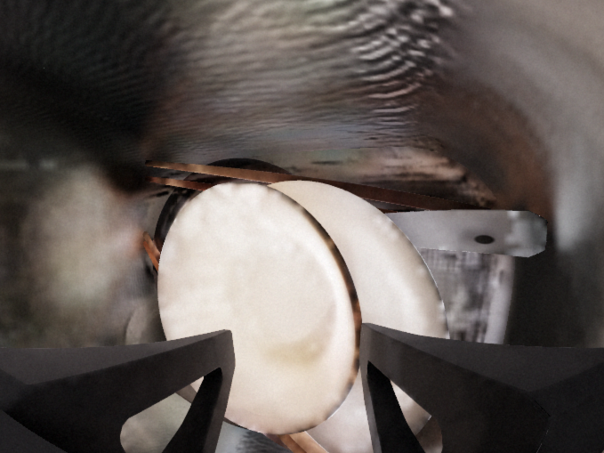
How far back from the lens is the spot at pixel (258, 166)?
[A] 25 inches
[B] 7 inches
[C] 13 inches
B
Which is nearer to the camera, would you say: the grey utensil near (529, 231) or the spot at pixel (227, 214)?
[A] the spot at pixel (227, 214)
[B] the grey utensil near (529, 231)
B
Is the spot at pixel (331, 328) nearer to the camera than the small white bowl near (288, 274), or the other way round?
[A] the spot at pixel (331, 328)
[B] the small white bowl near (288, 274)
A
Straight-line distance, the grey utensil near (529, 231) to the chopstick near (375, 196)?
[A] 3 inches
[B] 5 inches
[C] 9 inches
A
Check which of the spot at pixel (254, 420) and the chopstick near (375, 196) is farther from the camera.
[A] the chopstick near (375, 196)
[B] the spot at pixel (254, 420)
A
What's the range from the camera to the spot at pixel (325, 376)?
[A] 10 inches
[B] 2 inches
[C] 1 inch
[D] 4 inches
D
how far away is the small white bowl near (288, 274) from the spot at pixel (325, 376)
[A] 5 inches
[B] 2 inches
B
